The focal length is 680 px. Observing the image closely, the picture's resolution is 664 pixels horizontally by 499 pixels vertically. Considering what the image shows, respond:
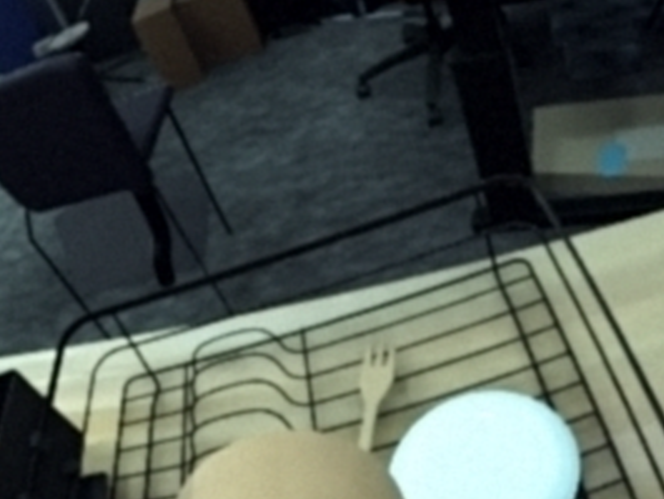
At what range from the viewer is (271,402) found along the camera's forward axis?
543mm

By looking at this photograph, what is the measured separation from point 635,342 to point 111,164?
1.180m

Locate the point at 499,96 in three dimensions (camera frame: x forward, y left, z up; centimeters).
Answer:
(146.4, -38.0, 33.5)

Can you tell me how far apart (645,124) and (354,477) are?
6.238ft

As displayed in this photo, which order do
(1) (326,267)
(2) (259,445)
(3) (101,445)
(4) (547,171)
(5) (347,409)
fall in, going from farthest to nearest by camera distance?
(1) (326,267)
(4) (547,171)
(3) (101,445)
(5) (347,409)
(2) (259,445)

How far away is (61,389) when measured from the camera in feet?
2.054

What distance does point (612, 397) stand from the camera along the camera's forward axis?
0.445 m

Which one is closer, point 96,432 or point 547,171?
point 96,432

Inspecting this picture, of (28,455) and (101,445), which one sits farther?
(101,445)

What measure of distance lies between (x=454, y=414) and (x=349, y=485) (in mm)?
326

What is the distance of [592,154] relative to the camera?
176.3 centimetres

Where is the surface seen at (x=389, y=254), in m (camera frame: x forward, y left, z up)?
(1.864, -0.158, -0.015)

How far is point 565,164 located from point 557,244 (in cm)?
131.1

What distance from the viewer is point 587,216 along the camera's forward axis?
1.660 meters

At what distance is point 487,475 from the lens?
401 mm

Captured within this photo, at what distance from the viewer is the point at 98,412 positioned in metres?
0.590

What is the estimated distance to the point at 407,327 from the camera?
0.555m
